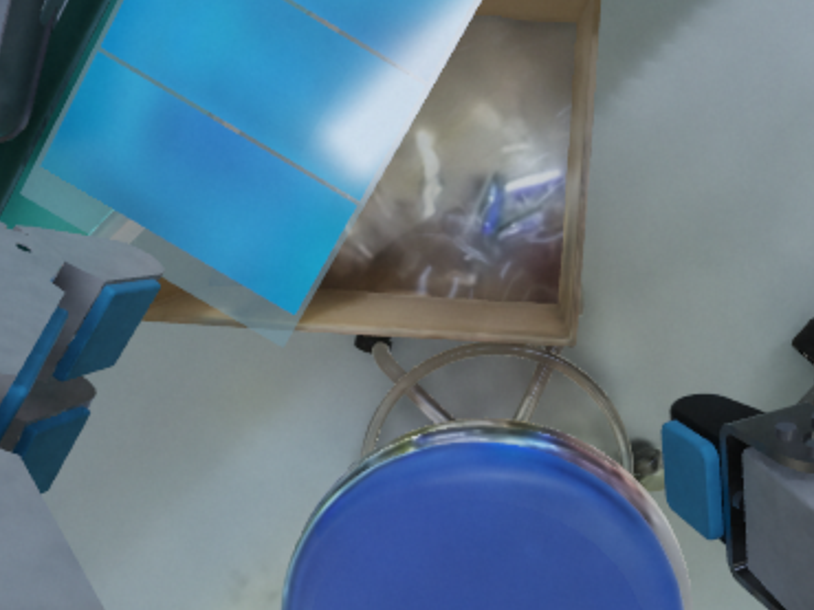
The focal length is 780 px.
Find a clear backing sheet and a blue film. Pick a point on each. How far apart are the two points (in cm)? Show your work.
Clear backing sheet: at (51, 199), depth ~ 25.6 cm
Blue film: at (291, 214), depth ~ 25.3 cm
Offset across the image ~ 8.0 cm
Depth offset = 25.6 - 25.3 = 0.3 cm
Total distance = sqrt(offset across the image**2 + depth offset**2) = sqrt(8.0**2 + 0.3**2) = 8.0 cm
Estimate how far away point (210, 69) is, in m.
0.25
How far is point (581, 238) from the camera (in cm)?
63.8
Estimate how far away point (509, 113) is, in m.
0.80
